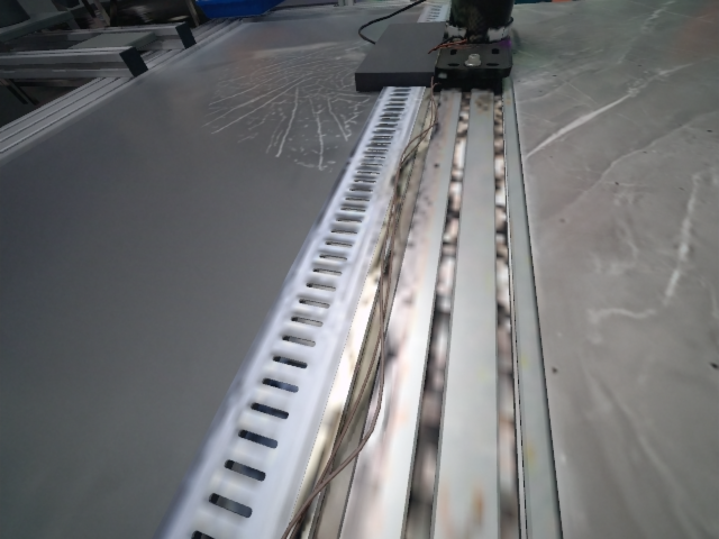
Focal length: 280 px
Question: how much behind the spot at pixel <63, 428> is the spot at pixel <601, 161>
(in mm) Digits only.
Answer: 71

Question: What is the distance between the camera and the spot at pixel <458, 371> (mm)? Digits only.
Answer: 122

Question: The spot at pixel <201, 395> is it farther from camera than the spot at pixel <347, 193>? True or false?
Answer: False.

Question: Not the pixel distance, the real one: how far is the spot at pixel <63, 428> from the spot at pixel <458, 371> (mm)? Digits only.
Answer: 184

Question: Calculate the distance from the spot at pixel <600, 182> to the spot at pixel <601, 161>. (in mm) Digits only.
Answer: 26

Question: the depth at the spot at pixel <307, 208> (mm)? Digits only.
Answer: 208

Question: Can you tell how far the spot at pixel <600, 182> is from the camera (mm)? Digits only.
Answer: 188

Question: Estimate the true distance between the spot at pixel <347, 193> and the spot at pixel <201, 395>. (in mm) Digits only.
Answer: 150

